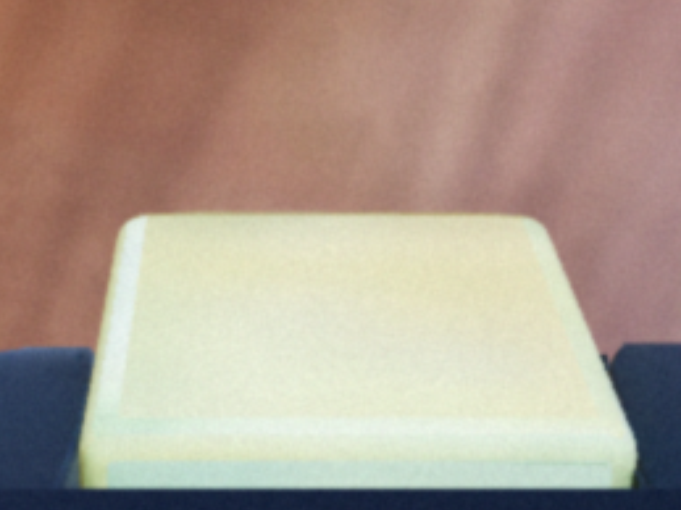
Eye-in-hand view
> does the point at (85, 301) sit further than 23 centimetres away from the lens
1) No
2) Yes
1
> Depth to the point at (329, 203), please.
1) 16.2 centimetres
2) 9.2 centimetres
1
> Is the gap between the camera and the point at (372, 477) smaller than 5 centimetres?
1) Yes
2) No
2
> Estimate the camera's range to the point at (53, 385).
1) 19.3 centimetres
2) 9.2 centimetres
2
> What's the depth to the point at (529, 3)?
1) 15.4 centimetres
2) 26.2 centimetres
1
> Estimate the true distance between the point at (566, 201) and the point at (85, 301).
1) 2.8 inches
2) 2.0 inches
2
